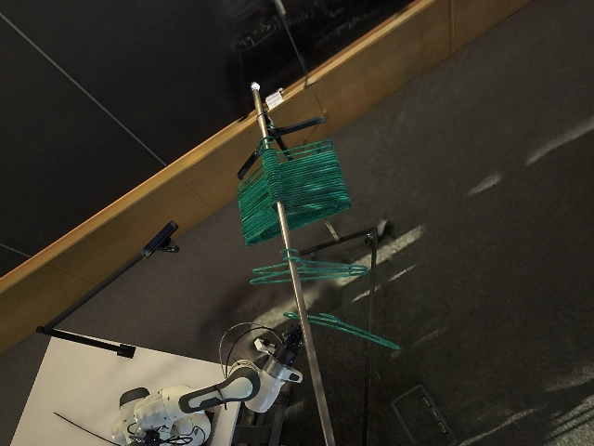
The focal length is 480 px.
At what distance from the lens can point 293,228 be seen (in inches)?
69.87

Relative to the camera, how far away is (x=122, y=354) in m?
2.486

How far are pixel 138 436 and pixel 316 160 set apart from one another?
1.116 meters

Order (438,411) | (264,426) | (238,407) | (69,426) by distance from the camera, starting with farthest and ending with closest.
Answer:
(264,426), (438,411), (69,426), (238,407)

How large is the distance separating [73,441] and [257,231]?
61.95 inches

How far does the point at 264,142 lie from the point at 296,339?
0.687m

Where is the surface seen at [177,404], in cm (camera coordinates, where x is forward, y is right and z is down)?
(151.1, -37.5, 57.0)

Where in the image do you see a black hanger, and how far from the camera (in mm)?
(281,130), 1849 mm

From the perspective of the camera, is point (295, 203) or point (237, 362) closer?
point (237, 362)

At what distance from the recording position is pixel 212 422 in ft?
7.281

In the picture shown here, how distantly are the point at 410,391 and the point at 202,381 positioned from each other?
1184 mm

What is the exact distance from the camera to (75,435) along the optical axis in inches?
94.84

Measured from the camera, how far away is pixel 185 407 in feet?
4.900

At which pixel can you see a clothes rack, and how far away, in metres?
(326, 432), 1.263 metres

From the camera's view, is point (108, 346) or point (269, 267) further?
point (108, 346)

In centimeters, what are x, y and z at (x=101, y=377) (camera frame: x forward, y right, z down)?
(249.3, -101.3, 80.1)

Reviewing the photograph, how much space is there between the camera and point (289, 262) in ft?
4.874

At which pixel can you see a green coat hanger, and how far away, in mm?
[320,318], 1592 mm

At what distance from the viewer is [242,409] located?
2.846 meters

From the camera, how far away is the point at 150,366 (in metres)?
2.437
